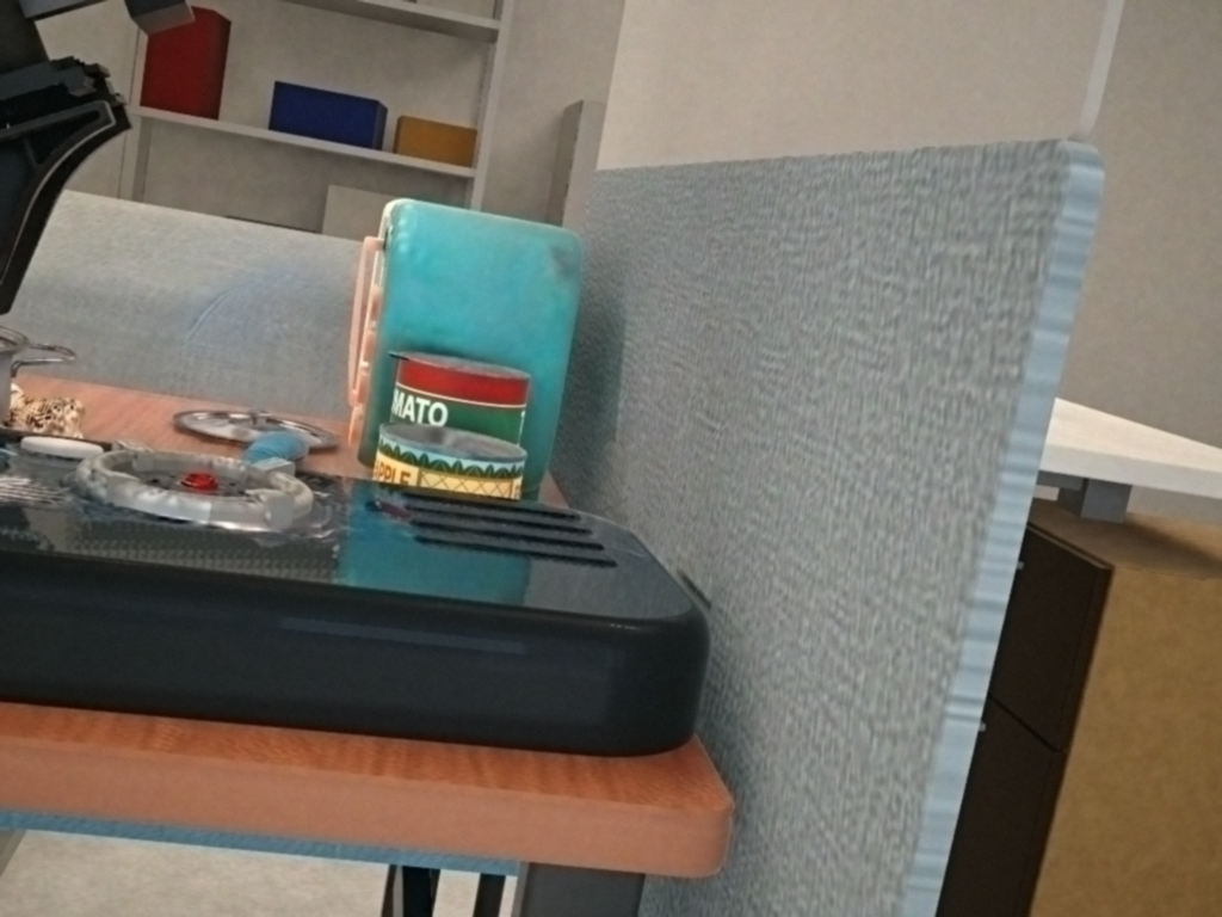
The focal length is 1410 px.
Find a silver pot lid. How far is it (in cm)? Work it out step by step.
Position in the image: (205, 425)
Opposite edges: (174, 423), (329, 431)
Size in pixels = sqrt((329 - 174)^2 + (431 - 423)^2) = 155 px
True size: about 9.8 cm
Distance = focal length * true size / size in pixels = 1410 * 9.8 / 155 = 89.1 cm
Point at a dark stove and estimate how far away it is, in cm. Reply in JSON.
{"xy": [198, 558], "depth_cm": 41.7}
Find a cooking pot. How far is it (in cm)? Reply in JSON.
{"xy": [10, 349], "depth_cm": 47.1}
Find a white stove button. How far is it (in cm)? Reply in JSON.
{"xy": [51, 444], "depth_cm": 52.3}
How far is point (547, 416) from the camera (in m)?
0.747
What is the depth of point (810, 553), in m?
0.421
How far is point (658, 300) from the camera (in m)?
0.683
